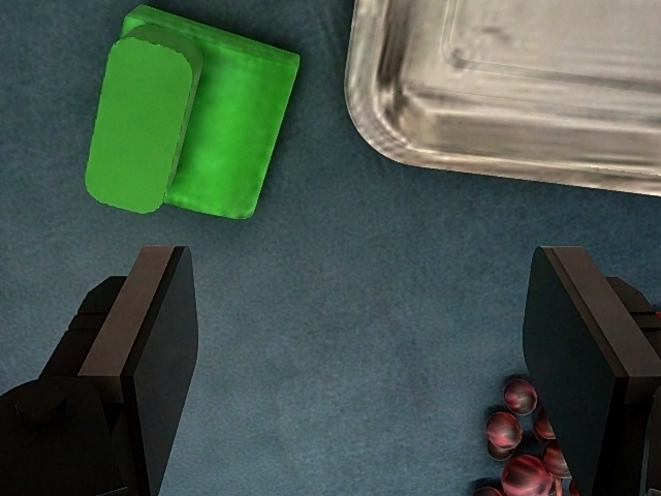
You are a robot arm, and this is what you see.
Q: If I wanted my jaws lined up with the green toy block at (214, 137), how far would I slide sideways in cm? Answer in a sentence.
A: Laterally, the green toy block at (214, 137) lies away from the gripper tips by 4.8 centimetres left.
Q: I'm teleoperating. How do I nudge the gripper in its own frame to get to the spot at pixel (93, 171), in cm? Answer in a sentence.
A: In gripper coordinates, the offset from the fingertips to the spot at pixel (93, 171) is 8.7 centimetres left, 3.1 centimetres down and 14.1 centimetres forward.
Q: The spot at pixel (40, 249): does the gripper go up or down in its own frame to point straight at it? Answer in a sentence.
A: To aim directly at the spot at pixel (40, 249), the end effector must shift, in its own frame, down.
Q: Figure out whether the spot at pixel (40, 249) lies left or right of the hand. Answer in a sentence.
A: Aligning the TCP with the spot at pixel (40, 249) requires a shift to the left.
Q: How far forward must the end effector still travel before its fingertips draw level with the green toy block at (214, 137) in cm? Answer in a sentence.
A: The forward distance from the fingertips along the approach axis to the green toy block at (214, 137) is 16.4 centimetres.
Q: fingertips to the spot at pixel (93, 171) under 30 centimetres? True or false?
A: True.
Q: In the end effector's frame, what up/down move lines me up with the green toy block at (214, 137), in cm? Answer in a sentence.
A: In gripper coordinates, the vertical correction needed to align with the green toy block at (214, 137) is 2.7 centimetres down.
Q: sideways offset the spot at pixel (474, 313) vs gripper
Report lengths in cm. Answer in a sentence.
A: The lateral move that lines the hand up with the spot at pixel (474, 313) is 6.1 centimetres right.
